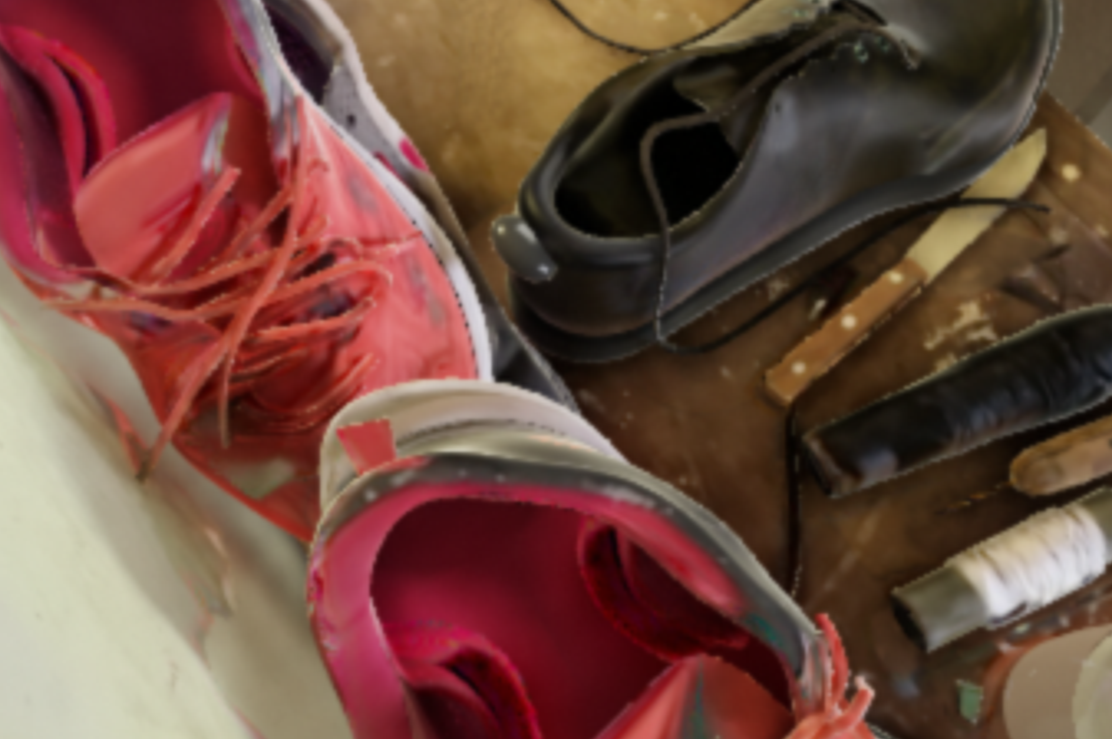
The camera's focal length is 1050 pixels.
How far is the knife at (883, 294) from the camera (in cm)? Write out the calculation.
Real span ≈ 13.5 cm
Opposite edges: (772, 395), (984, 204)
Span in the image = √((984 - 772)² + (395 - 204)²) = 285 px
Depth = focal length × real span / span in the image = 1050 × 13.5 / 285 = 49.7 cm
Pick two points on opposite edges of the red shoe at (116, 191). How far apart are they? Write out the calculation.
Real span ≈ 10.0 cm
Opposite edges: (12, 270), (286, 63)
Span in the image = √((286 - 12)² + (270 - 63)²) = 343 px
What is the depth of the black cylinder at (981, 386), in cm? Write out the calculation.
Real span ≈ 3.4 cm
Opposite edges: (970, 356), (999, 434)
Span in the image = √((999 - 970)² + (434 - 356)²) = 83 px
Depth = focal length × real span / span in the image = 1050 × 3.4 / 83 = 43.0 cm
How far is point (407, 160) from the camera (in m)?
0.423
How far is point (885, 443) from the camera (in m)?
0.427
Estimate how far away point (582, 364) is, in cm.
49.0
